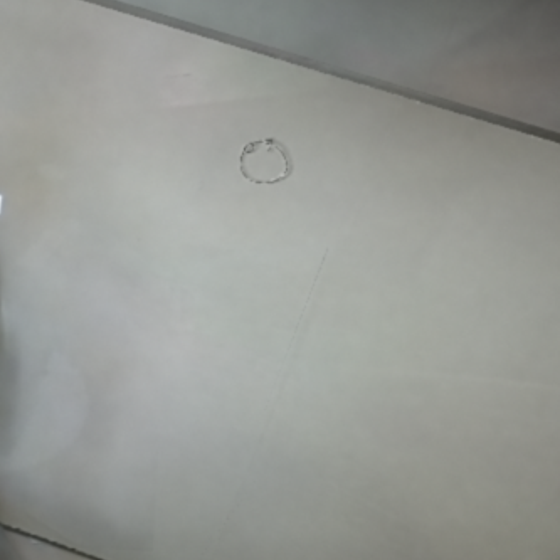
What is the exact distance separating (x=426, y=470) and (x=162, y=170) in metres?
1.153

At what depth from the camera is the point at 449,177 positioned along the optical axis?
1604 mm

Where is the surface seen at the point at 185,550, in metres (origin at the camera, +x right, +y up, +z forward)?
(-0.326, -0.933, 2.182)

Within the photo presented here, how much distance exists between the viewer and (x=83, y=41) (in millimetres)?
1511

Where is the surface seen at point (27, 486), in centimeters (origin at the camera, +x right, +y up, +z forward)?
(-87.4, -72.0, 212.3)

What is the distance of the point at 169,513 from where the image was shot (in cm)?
211.8

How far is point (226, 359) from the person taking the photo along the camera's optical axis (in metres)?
1.853

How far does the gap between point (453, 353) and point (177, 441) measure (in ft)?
2.804

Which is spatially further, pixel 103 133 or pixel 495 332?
pixel 495 332

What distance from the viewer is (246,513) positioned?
2.090 m

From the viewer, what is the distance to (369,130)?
156.8 cm

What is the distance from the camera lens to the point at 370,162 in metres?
1.599

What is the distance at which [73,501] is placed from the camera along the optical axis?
213.4 centimetres

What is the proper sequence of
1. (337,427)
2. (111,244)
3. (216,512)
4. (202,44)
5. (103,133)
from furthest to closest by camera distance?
(216,512)
(337,427)
(111,244)
(103,133)
(202,44)

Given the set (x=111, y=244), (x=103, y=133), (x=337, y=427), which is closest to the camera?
(x=103, y=133)

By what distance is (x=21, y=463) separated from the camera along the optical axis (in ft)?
6.829

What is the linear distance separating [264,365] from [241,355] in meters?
0.073

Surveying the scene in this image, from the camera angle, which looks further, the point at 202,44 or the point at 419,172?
the point at 419,172

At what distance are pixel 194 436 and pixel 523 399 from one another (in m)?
0.933

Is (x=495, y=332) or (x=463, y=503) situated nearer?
(x=495, y=332)

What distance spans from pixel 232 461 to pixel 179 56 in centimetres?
120.6

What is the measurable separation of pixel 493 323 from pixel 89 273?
1083 millimetres

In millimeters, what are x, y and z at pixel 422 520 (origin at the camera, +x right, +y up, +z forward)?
(425, -733, 2041)
